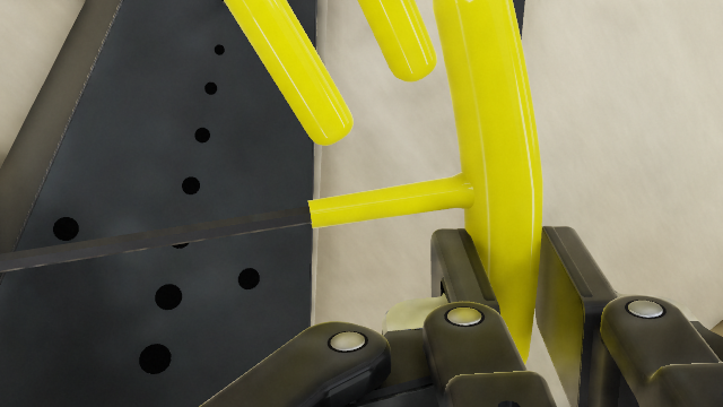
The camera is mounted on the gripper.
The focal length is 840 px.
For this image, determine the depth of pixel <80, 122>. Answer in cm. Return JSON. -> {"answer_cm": 27.4}
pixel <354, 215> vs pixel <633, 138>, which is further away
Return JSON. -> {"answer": "pixel <633, 138>"}
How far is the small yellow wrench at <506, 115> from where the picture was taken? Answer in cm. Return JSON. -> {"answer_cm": 15.0}
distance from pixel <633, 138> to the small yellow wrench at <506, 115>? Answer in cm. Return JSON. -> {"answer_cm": 25.9}
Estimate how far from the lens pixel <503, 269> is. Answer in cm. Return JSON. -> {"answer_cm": 16.0}
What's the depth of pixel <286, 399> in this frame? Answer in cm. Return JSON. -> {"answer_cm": 10.4}
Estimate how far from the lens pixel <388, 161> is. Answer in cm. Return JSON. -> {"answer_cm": 35.0}
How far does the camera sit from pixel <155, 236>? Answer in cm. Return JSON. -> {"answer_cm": 15.3}
